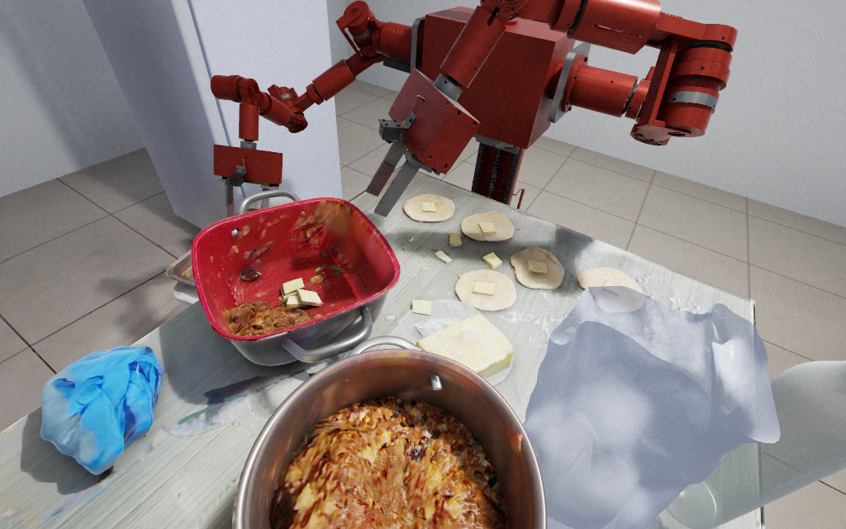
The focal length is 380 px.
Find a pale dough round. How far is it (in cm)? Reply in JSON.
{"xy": [469, 228], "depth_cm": 75.7}
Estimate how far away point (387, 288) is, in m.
0.494
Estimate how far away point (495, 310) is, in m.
0.607
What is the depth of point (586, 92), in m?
0.803
